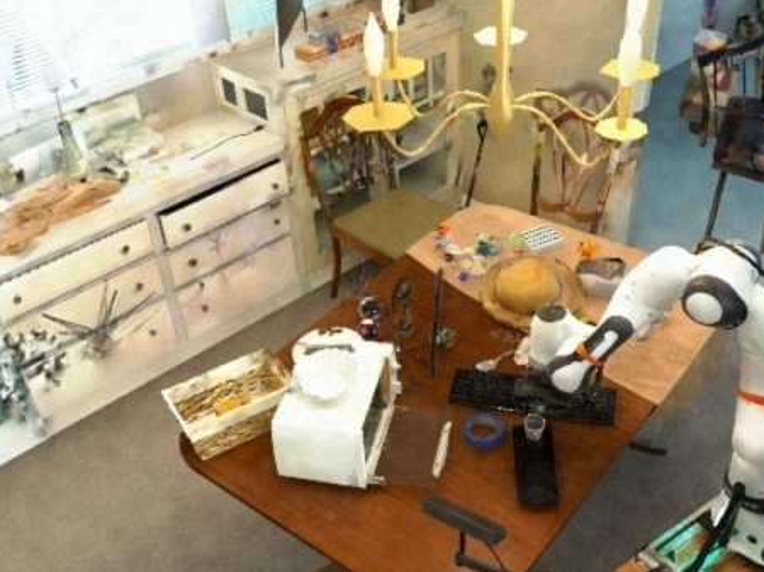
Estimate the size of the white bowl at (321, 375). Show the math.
Real span ≈ 16.1 cm
Edge pixels: (299, 386), (356, 358)
Span in the image = √((356 − 299)² + (386 − 358)²) = 64 px
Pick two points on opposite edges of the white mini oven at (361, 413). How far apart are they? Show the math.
Real span ≈ 45.5 cm
Edge pixels: (282, 402), (449, 427)
Span in the image = √((449 − 282)² + (427 − 402)²) = 169 px
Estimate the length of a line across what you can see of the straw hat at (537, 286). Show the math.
Real span ≈ 30.7 cm
Edge pixels: (482, 303), (575, 275)
Span in the image = √((575 − 482)² + (303 − 275)²) = 97 px
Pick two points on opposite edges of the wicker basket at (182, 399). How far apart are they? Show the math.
Real span ≈ 21.2 cm
Edge pixels: (219, 368), (251, 437)
Span in the image = √((251 − 219)² + (437 − 368)²) = 76 px
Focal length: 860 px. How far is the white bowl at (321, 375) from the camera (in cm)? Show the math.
Depth = focal length × real span / span in the image = 860 × 16.1 / 64 = 216.3 cm
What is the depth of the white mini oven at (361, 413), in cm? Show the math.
Depth = focal length × real span / span in the image = 860 × 45.5 / 169 = 231.5 cm
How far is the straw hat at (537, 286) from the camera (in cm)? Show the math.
Depth = focal length × real span / span in the image = 860 × 30.7 / 97 = 272.2 cm
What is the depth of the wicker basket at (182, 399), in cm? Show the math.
Depth = focal length × real span / span in the image = 860 × 21.2 / 76 = 239.9 cm
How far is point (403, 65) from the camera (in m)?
1.80
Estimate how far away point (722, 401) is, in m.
3.37
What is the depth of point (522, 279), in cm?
261.0
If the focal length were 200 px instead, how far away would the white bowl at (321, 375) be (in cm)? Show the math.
Depth = focal length × real span / span in the image = 200 × 16.1 / 64 = 50.3 cm
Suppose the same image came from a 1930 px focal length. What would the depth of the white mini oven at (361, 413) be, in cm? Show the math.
Depth = focal length × real span / span in the image = 1930 × 45.5 / 169 = 519.6 cm
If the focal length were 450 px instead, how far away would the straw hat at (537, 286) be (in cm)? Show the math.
Depth = focal length × real span / span in the image = 450 × 30.7 / 97 = 142.4 cm
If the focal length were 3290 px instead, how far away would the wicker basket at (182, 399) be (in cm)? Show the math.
Depth = focal length × real span / span in the image = 3290 × 21.2 / 76 = 917.7 cm
